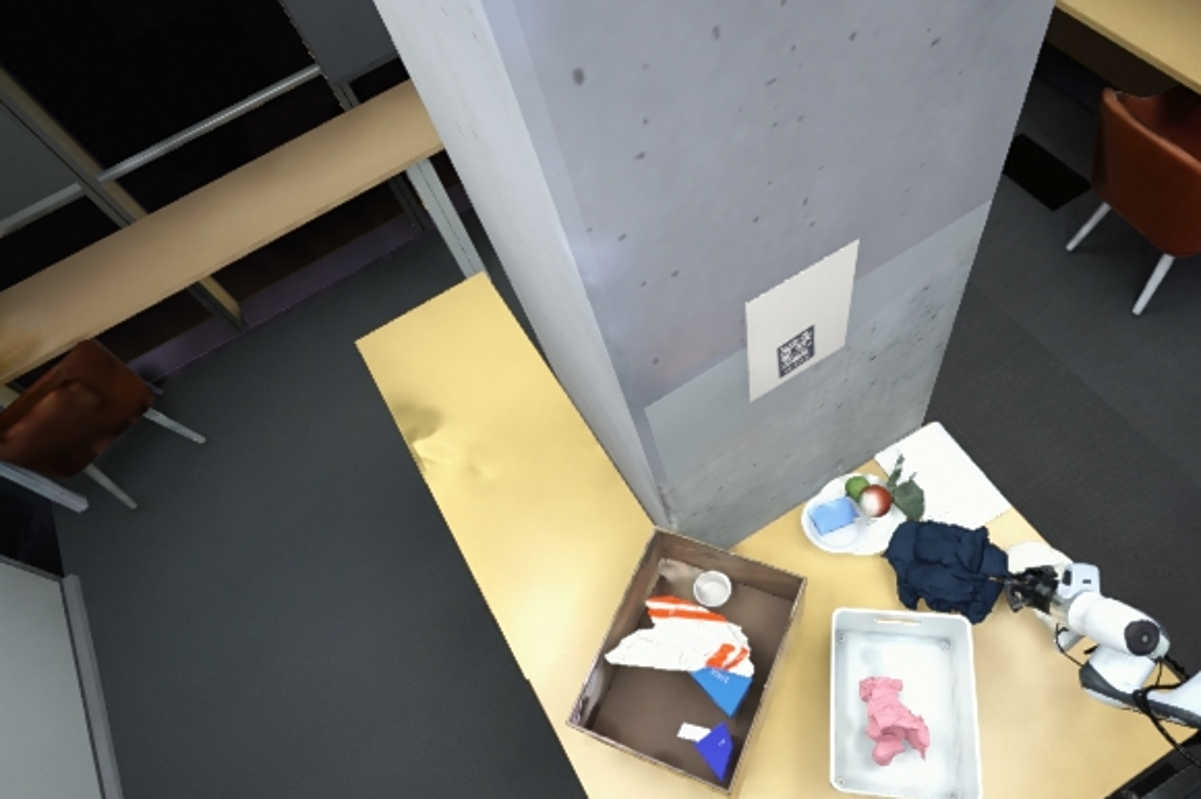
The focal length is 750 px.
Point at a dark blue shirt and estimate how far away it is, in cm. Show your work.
Location: (936, 570)
Edge pixels: (934, 610), (955, 523)
Apparent size = √((955 - 934)² + (610 - 523)²) = 89 px
Real size ≈ 20.6 cm
Depth = focal length × real size / apparent size = 750 × 20.6 / 89 = 173.6 cm
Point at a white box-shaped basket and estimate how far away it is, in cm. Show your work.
Location: (932, 677)
Edge pixels: (830, 707), (977, 707)
Apparent size = 977 - 830 = 147 px
Real size ≈ 32.6 cm
Depth = focal length × real size / apparent size = 750 × 32.6 / 147 = 166.3 cm
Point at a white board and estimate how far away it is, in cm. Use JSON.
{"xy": [961, 493], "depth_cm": 191.6}
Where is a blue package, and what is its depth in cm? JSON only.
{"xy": [725, 682], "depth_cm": 157.5}
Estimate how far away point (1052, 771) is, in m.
1.618
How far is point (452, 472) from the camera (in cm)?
219.3
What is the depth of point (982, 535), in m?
1.689
